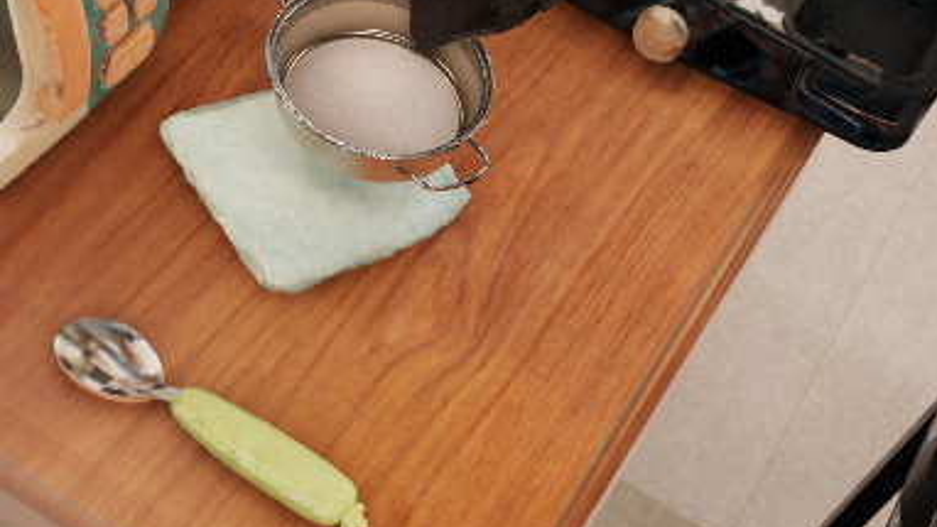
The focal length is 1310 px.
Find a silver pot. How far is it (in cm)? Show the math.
Location: (383, 116)
Edge pixels: (265, 57), (495, 91)
Size in pixels = √((495 - 265)² + (91 - 57)²) = 232 px
Real size ≈ 10.0 cm
Depth = focal length × real size / size in pixels = 1310 × 10.0 / 232 = 56.5 cm
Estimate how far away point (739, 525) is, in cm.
139.5
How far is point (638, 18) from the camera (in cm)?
70.7
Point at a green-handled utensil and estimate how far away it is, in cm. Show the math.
Location: (121, 356)
Edge pixels: (61, 331), (362, 509)
Size in pixels = √((362 - 61)² + (509 - 331)²) = 350 px
Real size ≈ 14.8 cm
Depth = focal length × real size / size in pixels = 1310 × 14.8 / 350 = 55.4 cm
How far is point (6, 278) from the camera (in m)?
0.566
